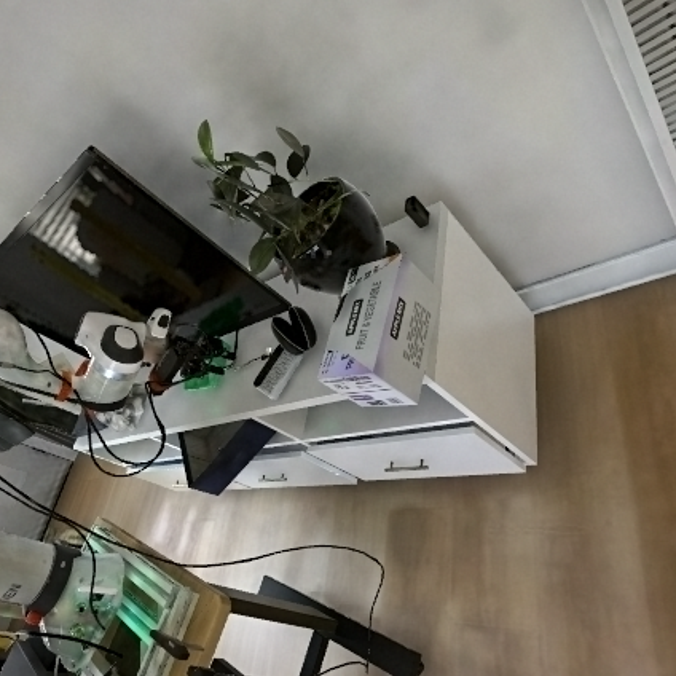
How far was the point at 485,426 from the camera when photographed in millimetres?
1122

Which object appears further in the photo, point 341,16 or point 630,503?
point 630,503

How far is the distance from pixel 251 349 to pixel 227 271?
27.6 cm

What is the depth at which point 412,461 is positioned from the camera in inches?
52.72

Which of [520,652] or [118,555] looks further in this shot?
[520,652]

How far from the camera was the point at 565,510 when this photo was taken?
1.260 metres

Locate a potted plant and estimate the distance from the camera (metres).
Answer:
[345,225], 1.005 metres

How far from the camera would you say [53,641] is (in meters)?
0.911

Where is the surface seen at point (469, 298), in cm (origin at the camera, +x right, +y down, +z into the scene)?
(30.4, -8.9, 118.7)

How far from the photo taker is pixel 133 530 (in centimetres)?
256.5

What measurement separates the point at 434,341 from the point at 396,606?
0.866m

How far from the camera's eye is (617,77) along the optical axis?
86.0 cm

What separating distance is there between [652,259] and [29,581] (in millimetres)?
1605

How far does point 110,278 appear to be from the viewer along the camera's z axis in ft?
4.444

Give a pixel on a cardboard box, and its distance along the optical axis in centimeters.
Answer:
[359,367], 88.1 centimeters

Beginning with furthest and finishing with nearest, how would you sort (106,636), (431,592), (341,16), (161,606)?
(431,592)
(106,636)
(341,16)
(161,606)

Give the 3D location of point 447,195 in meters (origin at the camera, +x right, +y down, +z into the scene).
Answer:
(0.270, -0.353, 1.282)

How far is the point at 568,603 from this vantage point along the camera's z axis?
1.155m

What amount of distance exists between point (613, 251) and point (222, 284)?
1.031 meters
